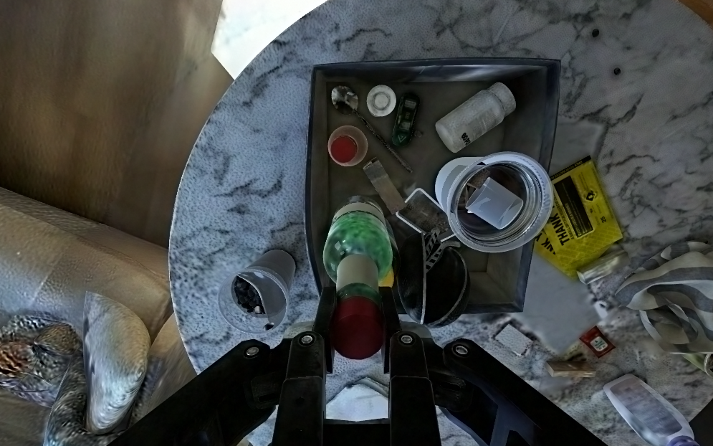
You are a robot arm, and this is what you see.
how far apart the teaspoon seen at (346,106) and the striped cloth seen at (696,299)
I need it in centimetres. 59.6 cm
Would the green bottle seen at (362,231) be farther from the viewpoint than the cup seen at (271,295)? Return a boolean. False
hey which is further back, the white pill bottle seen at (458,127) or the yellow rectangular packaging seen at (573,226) The yellow rectangular packaging
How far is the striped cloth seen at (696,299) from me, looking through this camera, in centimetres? 45.7 cm
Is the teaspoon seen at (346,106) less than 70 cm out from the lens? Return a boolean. True
